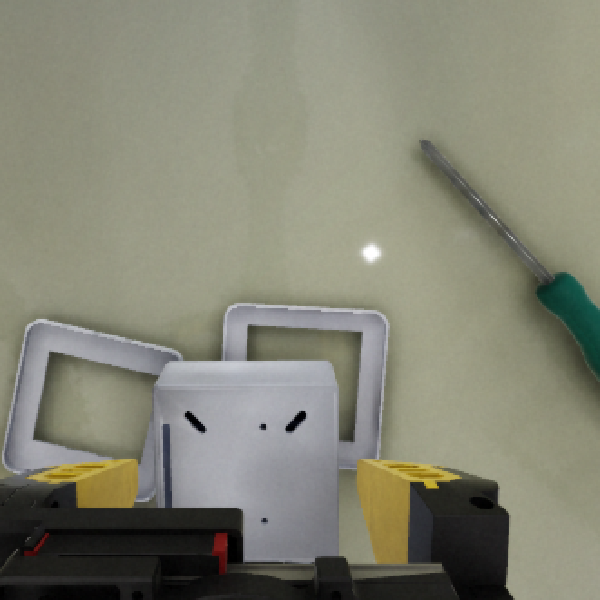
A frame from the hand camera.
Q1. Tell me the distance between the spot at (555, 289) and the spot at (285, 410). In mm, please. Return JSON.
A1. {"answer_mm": 148}

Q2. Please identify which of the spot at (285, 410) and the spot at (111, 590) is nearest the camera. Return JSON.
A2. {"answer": "spot at (111, 590)"}

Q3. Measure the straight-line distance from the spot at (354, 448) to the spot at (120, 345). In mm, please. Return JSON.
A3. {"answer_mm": 141}

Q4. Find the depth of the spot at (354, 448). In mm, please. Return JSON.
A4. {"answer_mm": 259}

